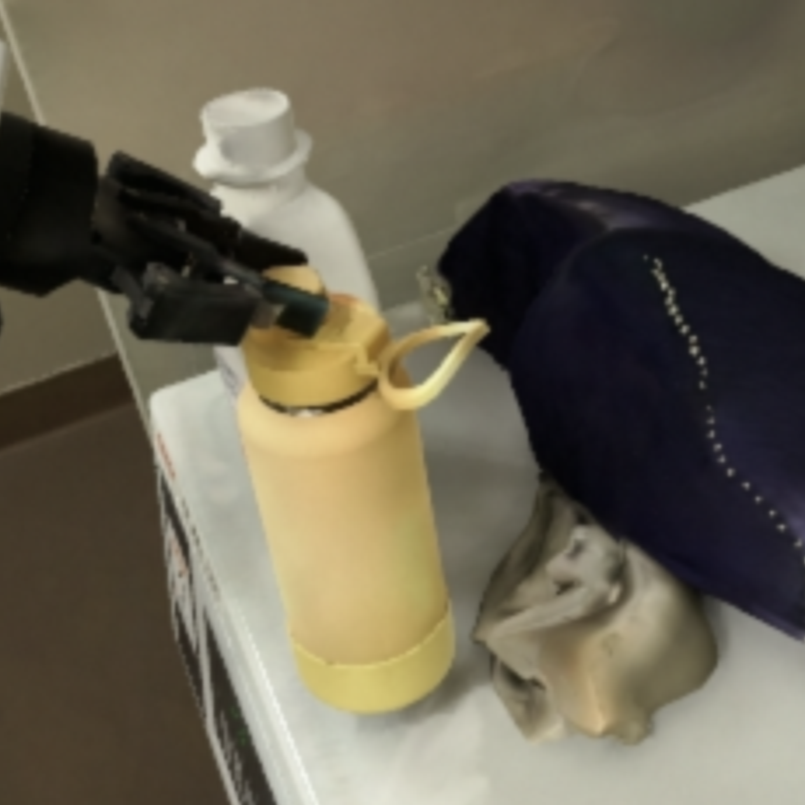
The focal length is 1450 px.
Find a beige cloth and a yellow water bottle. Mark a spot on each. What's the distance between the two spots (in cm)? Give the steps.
Beige cloth: pixel (551, 666), depth ≈ 81.7 cm
Yellow water bottle: pixel (390, 603), depth ≈ 77.2 cm
Gap across the image ≈ 9.9 cm
Depth gap = 81.7 - 77.2 = 4.5 cm
Distance = sqrt(gap across the image^2 + depth gap^2) = sqrt(9.9^2 + 4.5^2) = 10.9 cm
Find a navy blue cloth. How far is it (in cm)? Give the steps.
Pixel: (694, 383)
Edges: (634, 545), (802, 276)
Apparent size = sqrt((802 - 634)^2 + (545 - 276)^2) = 317 px
Actual size ≈ 19.9 cm
Distance = focal length * actual size / apparent size = 1450 * 19.9 / 317 = 91.0 cm
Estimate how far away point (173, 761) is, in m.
2.275
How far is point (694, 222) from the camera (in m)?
1.022
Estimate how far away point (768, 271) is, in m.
0.913
